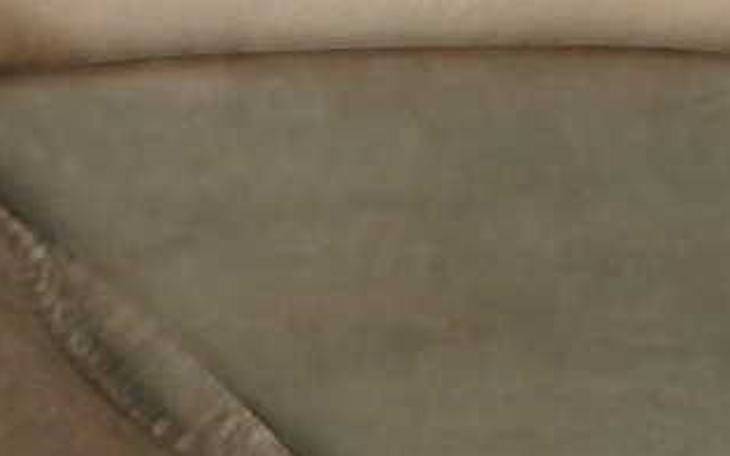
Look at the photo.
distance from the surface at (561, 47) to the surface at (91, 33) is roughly 0.051 m
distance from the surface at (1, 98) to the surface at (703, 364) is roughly 0.079 m
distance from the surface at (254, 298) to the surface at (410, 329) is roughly 0.016 m
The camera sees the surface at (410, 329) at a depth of 0.160 m.
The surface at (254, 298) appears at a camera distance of 0.160 m.
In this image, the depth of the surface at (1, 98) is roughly 0.166 m.
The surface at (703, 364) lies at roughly 0.161 m from the camera.
